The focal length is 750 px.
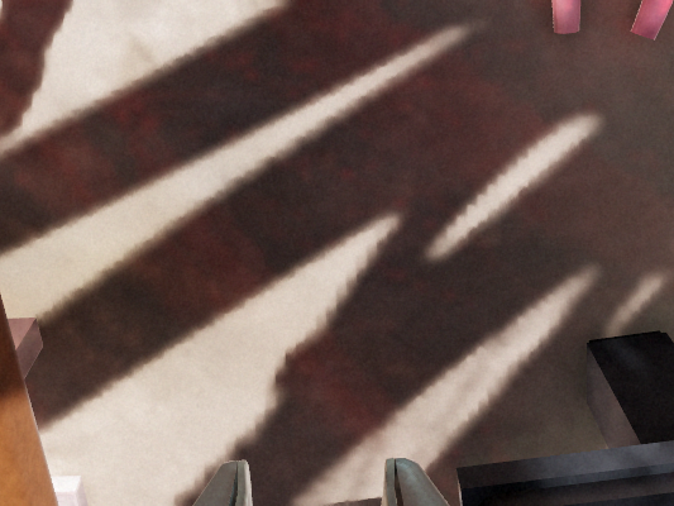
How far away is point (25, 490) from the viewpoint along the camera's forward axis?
143 millimetres

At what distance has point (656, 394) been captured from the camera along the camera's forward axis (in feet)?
1.189

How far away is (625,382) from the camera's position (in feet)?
1.223

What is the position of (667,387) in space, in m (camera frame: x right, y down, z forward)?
(0.160, 0.065, 0.365)

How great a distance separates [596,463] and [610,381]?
0.080 m

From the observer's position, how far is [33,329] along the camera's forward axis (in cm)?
32.1

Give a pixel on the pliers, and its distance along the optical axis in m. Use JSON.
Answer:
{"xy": [649, 19], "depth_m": 0.318}

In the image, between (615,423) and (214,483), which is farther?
(615,423)

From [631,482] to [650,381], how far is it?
3.33 inches

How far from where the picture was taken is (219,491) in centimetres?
8.8

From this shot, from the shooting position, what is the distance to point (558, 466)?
1.008 feet

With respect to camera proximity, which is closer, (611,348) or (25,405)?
(25,405)

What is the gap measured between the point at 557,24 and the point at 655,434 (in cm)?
18.7

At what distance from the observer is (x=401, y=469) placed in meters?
0.093

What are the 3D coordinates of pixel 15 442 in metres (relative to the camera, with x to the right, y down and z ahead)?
(-0.060, 0.035, 0.139)

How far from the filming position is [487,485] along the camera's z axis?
0.998 feet

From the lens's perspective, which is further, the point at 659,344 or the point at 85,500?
the point at 85,500
